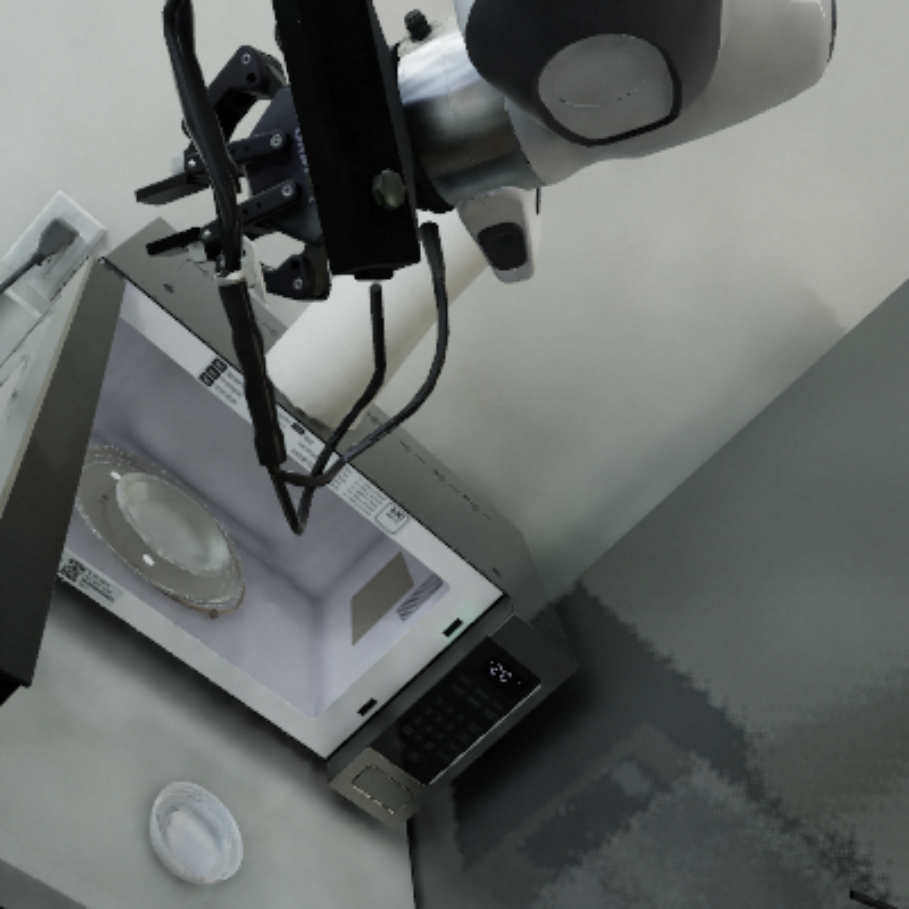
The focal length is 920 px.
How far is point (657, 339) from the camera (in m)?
1.200
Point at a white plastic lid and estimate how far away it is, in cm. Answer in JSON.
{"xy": [194, 844], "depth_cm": 78.7}
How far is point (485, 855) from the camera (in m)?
0.947
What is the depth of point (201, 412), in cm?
111.4
